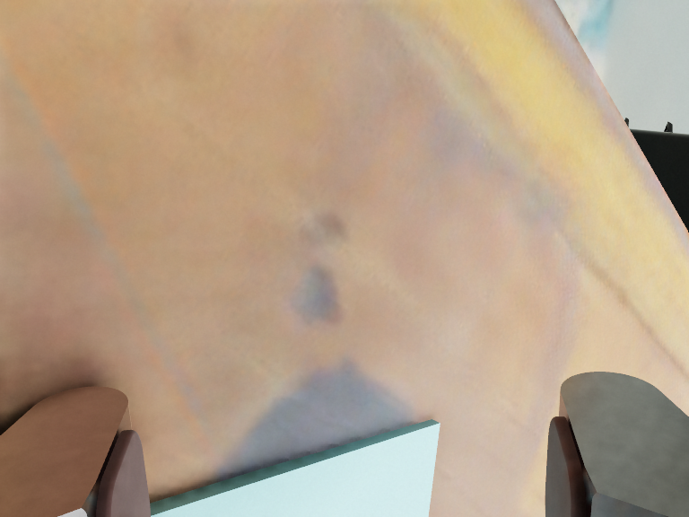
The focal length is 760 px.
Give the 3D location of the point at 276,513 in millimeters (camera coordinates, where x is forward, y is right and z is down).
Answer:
(216, -19, 72)

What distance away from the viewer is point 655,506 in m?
0.124

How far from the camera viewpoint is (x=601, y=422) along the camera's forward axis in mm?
149

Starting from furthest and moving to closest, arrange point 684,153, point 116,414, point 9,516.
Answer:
point 684,153, point 116,414, point 9,516

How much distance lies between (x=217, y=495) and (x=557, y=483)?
0.303 feet

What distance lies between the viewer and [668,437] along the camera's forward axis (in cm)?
14.3

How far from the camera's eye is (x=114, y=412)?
0.523 feet

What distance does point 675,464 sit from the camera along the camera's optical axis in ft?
0.442

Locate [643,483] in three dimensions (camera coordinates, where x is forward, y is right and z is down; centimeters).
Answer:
(13.0, 5.1, 3.8)

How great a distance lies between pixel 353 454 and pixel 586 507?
0.356 feet

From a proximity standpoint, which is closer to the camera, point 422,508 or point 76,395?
point 76,395

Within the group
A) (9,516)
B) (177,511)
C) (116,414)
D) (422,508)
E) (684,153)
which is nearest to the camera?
(9,516)

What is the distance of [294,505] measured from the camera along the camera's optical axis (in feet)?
0.723

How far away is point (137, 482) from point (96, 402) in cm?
2.0

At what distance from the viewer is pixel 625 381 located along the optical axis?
6.49 inches

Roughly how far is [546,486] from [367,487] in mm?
88

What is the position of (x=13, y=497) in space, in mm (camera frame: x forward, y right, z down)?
(132, -57, 42)

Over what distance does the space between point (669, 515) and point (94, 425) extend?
10.8 centimetres

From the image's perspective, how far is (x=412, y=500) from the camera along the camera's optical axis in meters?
0.259

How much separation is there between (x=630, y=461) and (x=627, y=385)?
30mm

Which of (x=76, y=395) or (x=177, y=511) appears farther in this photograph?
(x=177, y=511)

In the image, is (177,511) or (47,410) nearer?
(47,410)

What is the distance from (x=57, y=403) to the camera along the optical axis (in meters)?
0.164
